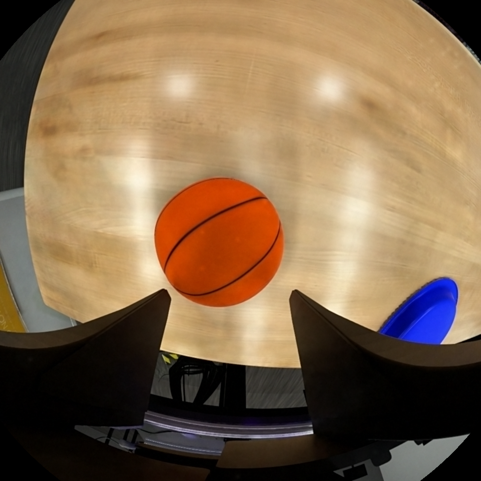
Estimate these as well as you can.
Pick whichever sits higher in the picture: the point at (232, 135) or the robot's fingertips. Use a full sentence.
The point at (232, 135) is higher in the picture.
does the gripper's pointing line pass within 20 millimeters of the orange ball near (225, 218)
No.
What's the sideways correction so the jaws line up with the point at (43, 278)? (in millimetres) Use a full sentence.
Measured sideways from the fingers, the position of the point at (43, 278) is 292 millimeters to the left.
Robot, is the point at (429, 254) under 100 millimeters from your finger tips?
No.
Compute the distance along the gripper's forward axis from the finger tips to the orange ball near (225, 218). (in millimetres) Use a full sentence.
The approach-axis offset between the TCP and the orange ball near (225, 218) is 20 millimeters.
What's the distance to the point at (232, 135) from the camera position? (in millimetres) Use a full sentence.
By my estimate, the point at (232, 135) is 157 millimeters from the camera.
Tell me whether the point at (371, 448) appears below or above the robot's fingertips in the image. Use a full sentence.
The point at (371, 448) appears below the robot's fingertips in the image.
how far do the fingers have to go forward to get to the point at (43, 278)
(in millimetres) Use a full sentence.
Ignoring sideways offset, the point at (43, 278) is ahead of the fingertips along the gripper's axis by 49 millimeters.
